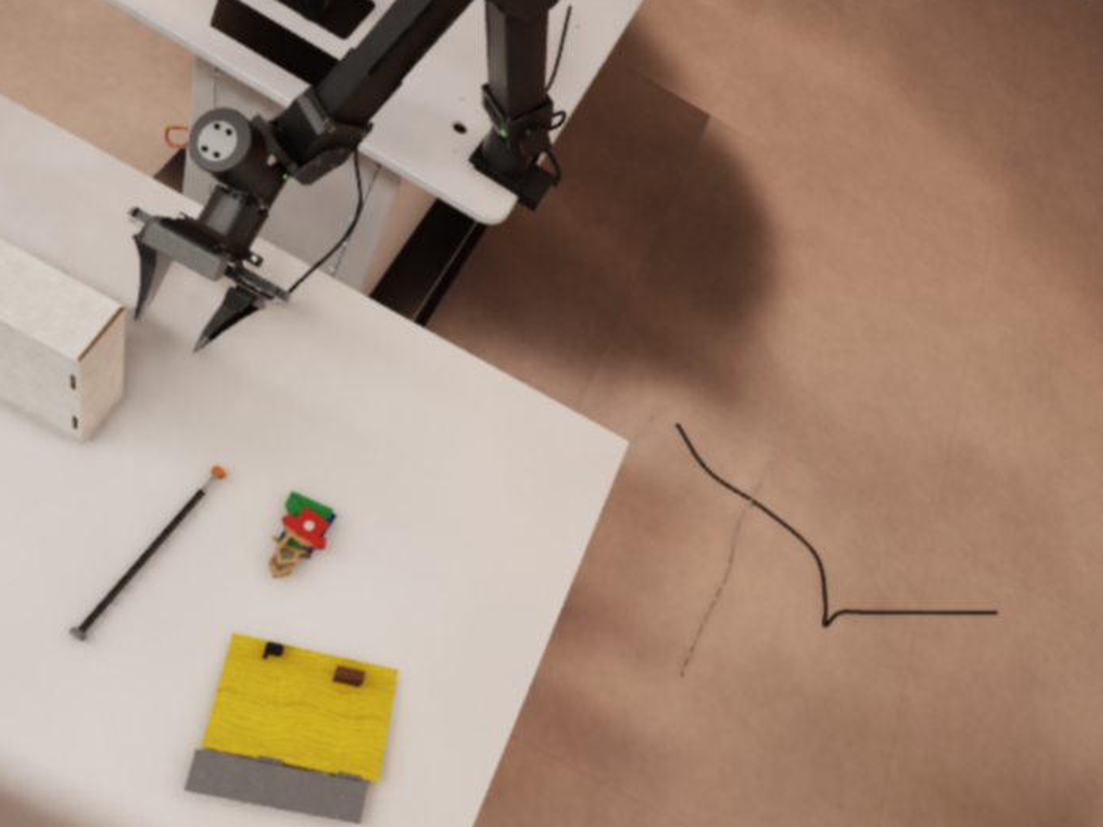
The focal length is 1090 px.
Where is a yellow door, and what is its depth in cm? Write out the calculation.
Position in the image: (311, 706)
Edges: (211, 712), (384, 750)
Apparent size = √((384 - 211)² + (750 - 712)²) = 177 px
Real size ≈ 15.5 cm
Depth = focal length × real size / apparent size = 1090 × 15.5 / 177 = 95.5 cm
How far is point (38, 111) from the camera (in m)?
2.05
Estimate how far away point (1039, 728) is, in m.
2.16
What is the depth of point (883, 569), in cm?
221.2
